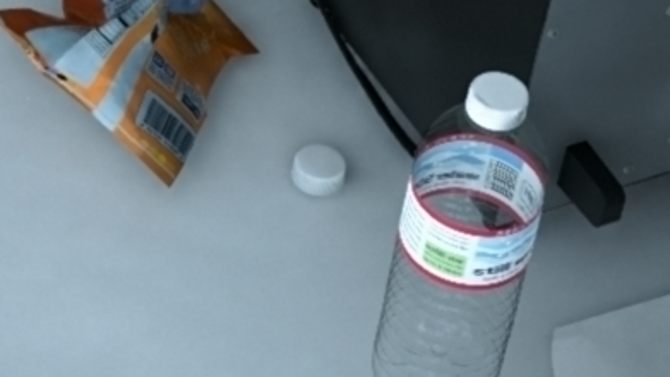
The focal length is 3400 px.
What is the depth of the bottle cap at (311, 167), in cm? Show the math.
True span ≈ 2.7 cm
Edges: (293, 163), (344, 176)
Span in pixels = √((344 - 293)² + (176 - 163)²) = 53 px
Depth = focal length · true span / span in pixels = 3400 · 2.7 / 53 = 173.2 cm
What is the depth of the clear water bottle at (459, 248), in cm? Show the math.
True span ≈ 6.2 cm
Edges: (396, 234), (527, 263)
Span in pixels = √((527 - 396)² + (263 - 234)²) = 134 px
Depth = focal length · true span / span in pixels = 3400 · 6.2 / 134 = 157.3 cm
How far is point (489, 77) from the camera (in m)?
1.545
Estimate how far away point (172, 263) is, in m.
1.706
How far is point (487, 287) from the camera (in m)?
1.577
